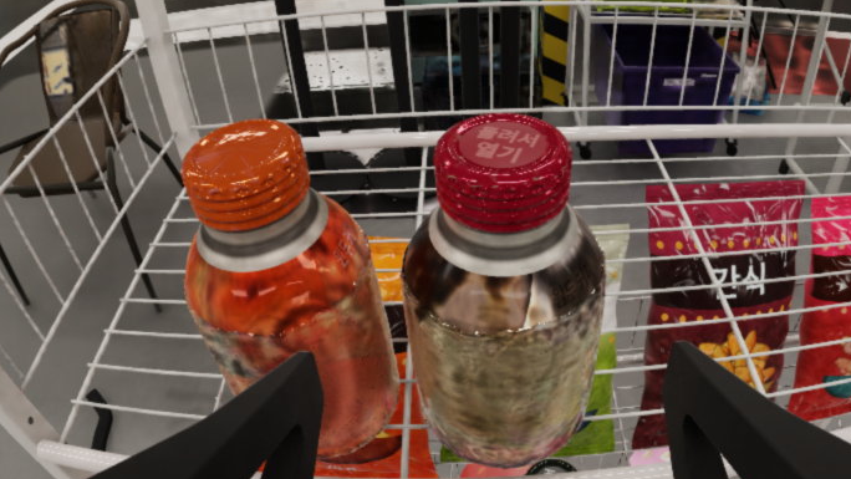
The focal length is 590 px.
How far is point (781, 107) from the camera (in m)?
0.394
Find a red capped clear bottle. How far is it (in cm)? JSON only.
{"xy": [538, 294], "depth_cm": 15.8}
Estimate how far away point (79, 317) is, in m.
1.313
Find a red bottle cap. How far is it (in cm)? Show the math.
Location: (520, 176)
Opposite edges: (434, 172), (571, 172)
Size in pixels = 571 - 434 = 137 px
Real size ≈ 3.6 cm
Depth = focal length · real size / size in pixels = 590 · 3.6 / 137 = 15.5 cm
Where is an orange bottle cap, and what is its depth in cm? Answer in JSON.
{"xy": [250, 176], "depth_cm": 14.7}
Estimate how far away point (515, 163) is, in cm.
15.0
